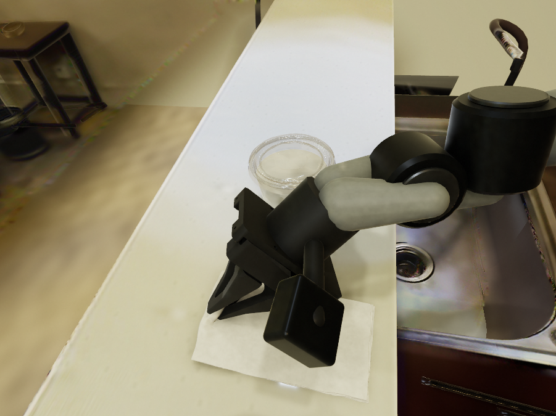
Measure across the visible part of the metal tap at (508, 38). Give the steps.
Real span ≈ 11.6 cm
Endpoints: (504, 19), (518, 74)
Span in the image = sqrt((518 - 504)^2 + (74 - 19)^2) = 57 px
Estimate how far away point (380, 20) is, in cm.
81.5
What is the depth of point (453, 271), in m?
0.848
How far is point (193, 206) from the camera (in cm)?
47.4
